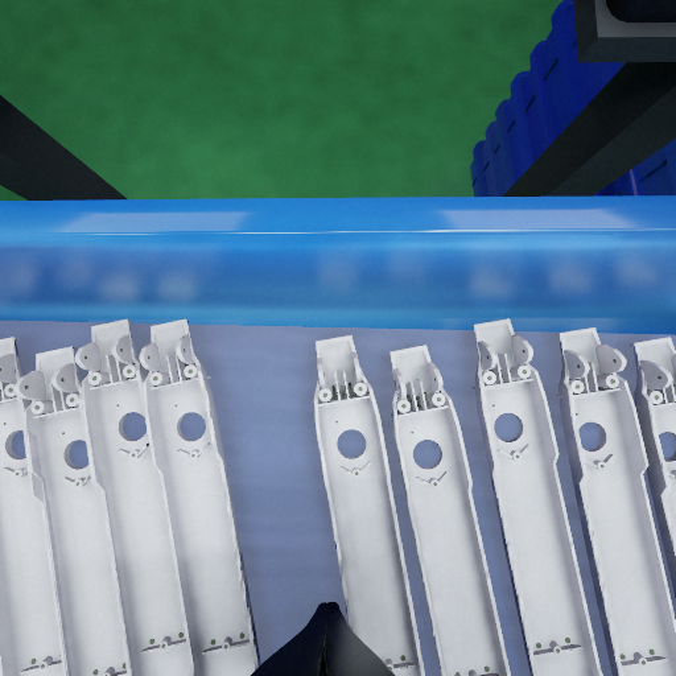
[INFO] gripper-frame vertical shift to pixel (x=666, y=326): up by 5.1 inches
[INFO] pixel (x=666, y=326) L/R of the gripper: right
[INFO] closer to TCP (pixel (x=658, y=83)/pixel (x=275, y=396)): pixel (x=275, y=396)
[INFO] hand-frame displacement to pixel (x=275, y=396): left by 1.0 inches; up by 3.7 inches; forward by 0.2 inches
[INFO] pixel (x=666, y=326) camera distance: 6.5 inches
